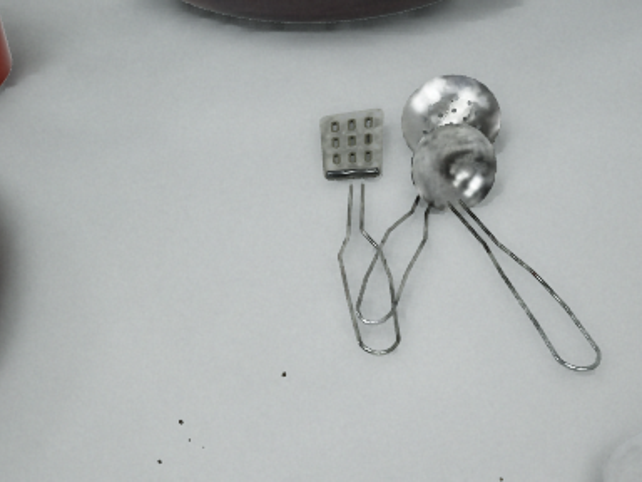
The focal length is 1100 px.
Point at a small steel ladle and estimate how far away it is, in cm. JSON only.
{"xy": [452, 184], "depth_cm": 48.7}
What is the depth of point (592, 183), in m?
0.490
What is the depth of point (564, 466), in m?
0.379
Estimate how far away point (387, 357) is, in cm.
42.3
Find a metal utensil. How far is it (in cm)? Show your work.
Location: (328, 134)
Edge pixels: (321, 146), (382, 142)
Apparent span = √((382 − 321)² + (146 − 142)²) = 61 px
Physical span ≈ 2.9 cm
Distance = focal length × physical span / apparent span = 1100 × 2.9 / 61 = 52.3 cm
